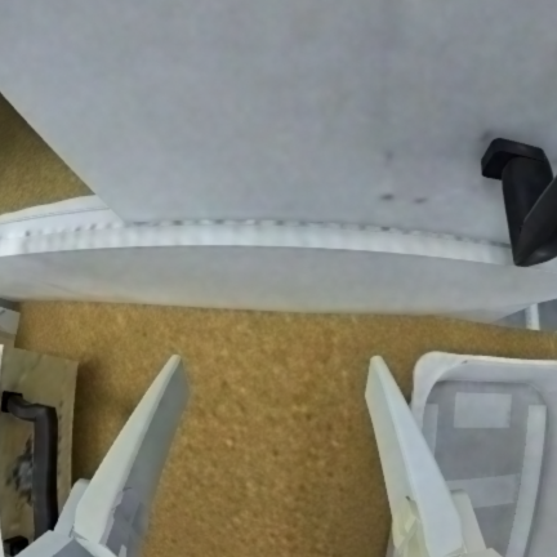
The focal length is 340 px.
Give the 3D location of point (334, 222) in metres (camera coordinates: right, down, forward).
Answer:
(0.040, -0.041, 0.246)

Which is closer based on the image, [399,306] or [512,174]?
[512,174]

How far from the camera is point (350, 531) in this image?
362mm

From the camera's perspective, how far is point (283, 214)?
243mm

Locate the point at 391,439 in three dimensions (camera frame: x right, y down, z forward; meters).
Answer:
(0.029, 0.041, 0.077)

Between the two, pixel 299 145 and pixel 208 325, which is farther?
pixel 208 325

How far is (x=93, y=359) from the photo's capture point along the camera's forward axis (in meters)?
0.487

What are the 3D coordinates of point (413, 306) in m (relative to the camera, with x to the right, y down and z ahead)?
(0.165, 0.031, 0.395)

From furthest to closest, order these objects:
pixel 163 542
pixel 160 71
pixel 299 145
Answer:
pixel 163 542 → pixel 299 145 → pixel 160 71

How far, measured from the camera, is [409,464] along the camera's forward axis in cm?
6.5

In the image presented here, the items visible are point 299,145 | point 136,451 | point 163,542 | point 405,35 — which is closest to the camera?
point 136,451

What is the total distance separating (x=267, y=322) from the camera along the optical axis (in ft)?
1.553

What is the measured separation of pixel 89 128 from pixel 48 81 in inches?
1.54

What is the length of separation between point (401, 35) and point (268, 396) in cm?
42.6

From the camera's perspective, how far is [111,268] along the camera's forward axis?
324 mm

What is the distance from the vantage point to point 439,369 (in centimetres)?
33.1

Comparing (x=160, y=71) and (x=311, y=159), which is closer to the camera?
(x=160, y=71)

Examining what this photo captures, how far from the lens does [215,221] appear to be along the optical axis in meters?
0.259

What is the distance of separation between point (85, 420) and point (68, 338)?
0.143 m

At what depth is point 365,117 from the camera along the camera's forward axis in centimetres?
14.6

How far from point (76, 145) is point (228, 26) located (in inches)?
4.68

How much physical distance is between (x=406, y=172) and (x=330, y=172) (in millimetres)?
43

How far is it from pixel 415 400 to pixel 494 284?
0.481 feet
